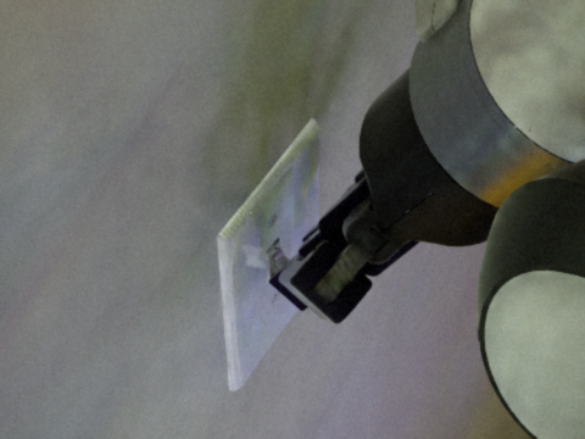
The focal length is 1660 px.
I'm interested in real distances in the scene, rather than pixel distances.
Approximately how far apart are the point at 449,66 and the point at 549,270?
143 mm

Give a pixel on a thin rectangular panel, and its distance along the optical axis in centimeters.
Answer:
(245, 243), 74.5 centimeters

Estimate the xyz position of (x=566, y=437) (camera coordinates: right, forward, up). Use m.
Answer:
(0.079, 0.481, -0.063)

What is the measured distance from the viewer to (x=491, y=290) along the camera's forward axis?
485mm

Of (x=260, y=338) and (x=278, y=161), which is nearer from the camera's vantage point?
(x=278, y=161)

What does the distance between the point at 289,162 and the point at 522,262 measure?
287mm

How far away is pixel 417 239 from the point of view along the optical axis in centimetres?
66.1

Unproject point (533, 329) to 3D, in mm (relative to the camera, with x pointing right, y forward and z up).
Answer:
(68, 471, -31)

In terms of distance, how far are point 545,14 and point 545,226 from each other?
0.317 feet

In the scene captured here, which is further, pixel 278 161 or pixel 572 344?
pixel 278 161

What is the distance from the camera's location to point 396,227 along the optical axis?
0.66m

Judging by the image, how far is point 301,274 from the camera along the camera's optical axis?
0.67 metres

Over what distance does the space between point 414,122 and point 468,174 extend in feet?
0.11

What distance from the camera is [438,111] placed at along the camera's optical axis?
599mm

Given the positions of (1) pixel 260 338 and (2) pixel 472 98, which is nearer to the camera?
(2) pixel 472 98

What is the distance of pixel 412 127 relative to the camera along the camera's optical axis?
626 mm

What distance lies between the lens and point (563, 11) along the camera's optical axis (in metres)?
0.53

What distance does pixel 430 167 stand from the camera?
62.4 cm
